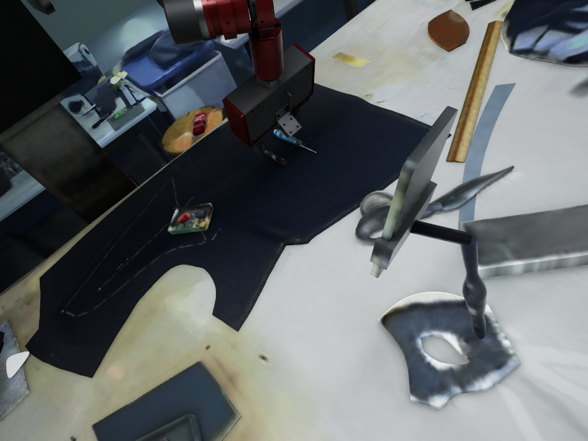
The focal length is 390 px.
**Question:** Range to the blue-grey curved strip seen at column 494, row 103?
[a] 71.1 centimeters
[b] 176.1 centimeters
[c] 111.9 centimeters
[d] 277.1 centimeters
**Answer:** [a]

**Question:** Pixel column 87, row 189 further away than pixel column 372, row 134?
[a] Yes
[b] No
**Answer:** [a]

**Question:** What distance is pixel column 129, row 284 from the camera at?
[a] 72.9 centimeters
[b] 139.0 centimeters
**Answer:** [a]

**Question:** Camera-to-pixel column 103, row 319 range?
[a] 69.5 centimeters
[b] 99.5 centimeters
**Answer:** [a]

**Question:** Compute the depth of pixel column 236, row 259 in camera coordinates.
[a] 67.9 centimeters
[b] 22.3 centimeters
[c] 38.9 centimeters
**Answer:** [a]

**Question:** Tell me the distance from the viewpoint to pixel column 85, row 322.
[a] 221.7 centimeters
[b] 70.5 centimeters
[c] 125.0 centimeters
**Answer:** [b]

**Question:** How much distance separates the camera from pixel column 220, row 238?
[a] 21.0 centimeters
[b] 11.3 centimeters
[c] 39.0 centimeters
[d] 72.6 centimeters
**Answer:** [d]

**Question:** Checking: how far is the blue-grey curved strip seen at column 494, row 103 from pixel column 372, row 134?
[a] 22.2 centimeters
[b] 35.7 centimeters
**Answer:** [a]

